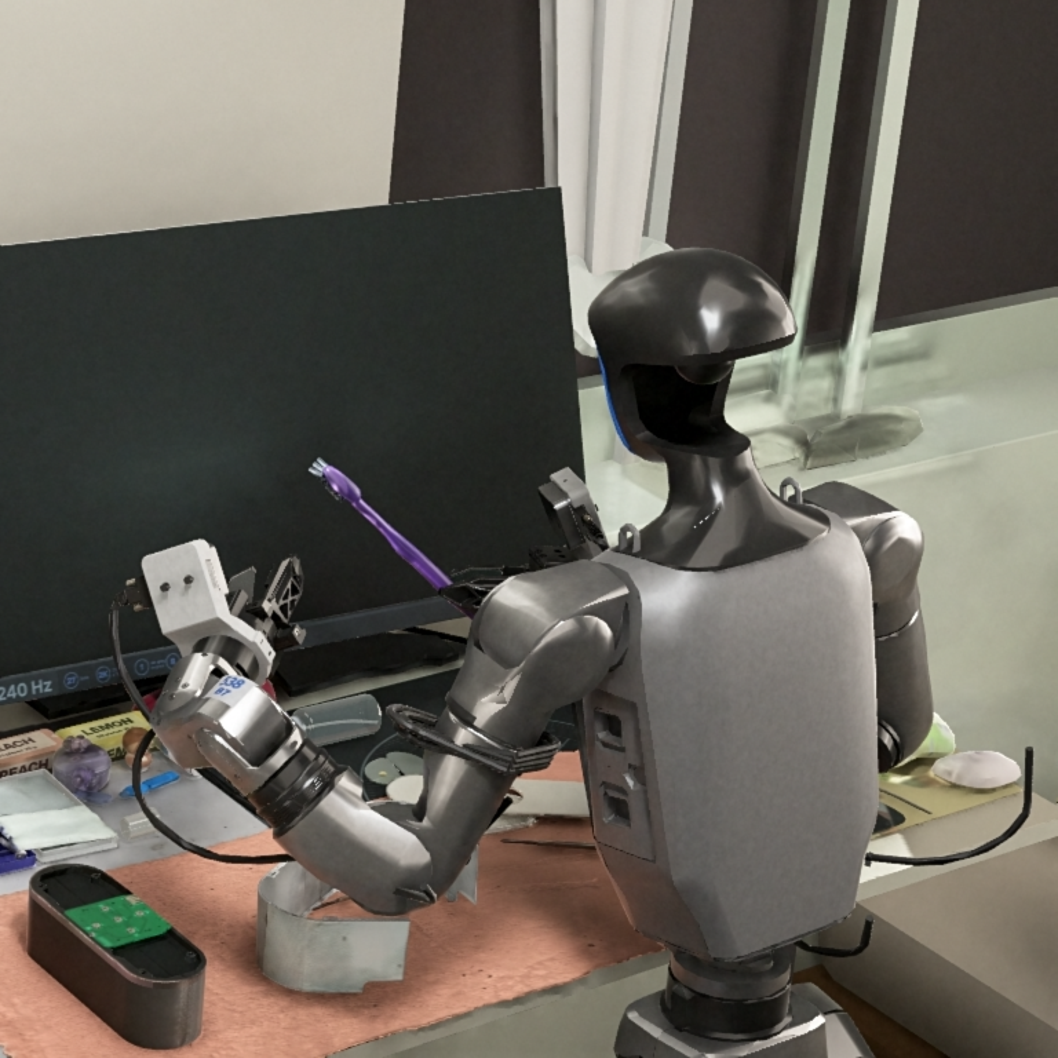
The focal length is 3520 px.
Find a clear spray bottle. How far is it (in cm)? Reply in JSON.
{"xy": [354, 714], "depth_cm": 285.4}
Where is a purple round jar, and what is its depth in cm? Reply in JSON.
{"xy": [75, 761], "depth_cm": 273.4}
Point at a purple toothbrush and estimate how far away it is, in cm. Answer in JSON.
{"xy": [329, 480], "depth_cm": 252.3}
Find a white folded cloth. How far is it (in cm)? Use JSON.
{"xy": [36, 830], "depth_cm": 265.1}
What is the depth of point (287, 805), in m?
2.346
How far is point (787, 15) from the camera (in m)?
3.387
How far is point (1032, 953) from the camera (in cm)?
347.9
